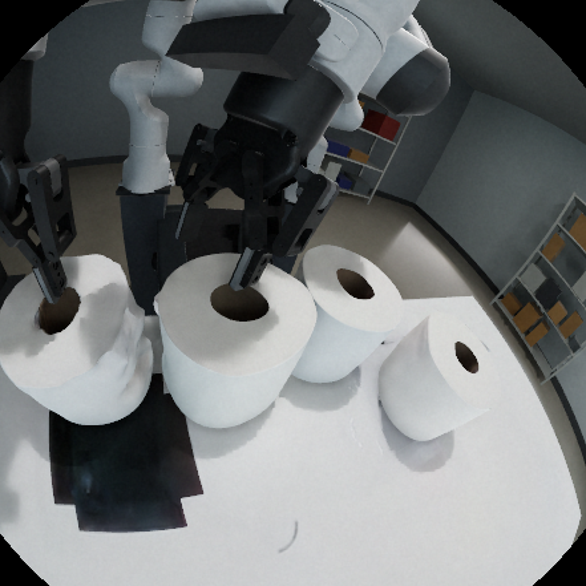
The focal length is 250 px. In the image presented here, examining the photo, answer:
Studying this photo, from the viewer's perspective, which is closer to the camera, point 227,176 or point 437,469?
point 227,176

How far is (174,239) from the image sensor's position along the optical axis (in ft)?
2.16

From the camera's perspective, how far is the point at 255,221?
16.5 cm

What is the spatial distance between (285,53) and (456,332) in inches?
12.28

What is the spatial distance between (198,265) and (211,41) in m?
0.17

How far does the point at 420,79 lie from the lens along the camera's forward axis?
0.16 metres

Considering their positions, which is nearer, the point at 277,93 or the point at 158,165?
the point at 277,93

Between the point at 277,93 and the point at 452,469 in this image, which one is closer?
the point at 277,93

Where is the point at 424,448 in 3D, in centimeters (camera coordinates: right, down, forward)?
(16.8, 19.4, 24.8)

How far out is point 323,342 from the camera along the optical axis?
232 mm

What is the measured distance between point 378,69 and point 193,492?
418 millimetres

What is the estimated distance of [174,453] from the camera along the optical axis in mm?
178

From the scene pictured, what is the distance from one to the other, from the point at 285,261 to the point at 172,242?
461 millimetres

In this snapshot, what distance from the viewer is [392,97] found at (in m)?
0.19

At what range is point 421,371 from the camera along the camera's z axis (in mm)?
230

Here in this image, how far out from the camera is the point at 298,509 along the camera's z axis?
171 mm

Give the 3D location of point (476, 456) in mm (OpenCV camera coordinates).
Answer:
(275, 237, 250)

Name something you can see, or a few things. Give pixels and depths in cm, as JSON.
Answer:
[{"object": "white toilet paper roll", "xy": [225, 332], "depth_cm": 17.0}]
